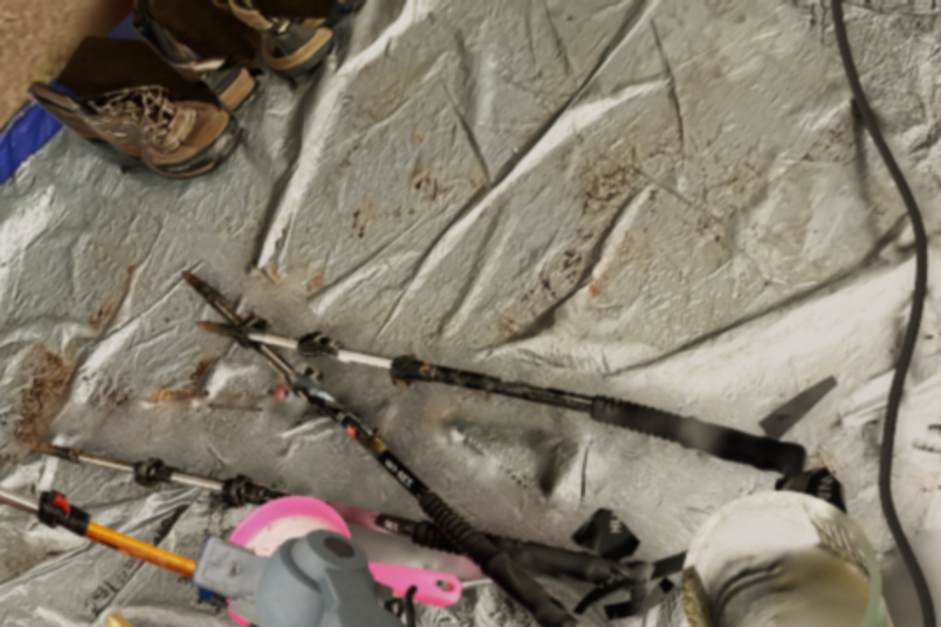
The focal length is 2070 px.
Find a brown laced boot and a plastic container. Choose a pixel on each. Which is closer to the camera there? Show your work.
Brown laced boot: at (198, 142), depth ≈ 245.8 cm
Plastic container: at (798, 587), depth ≈ 199.4 cm
Comparison: 199.4 < 245.8
Answer: plastic container
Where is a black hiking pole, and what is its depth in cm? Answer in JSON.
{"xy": [737, 440], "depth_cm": 207.9}
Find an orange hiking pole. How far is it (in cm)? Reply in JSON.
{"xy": [63, 514], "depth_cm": 191.1}
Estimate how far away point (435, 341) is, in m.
2.29
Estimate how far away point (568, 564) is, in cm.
209.5
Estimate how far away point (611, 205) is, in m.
2.27
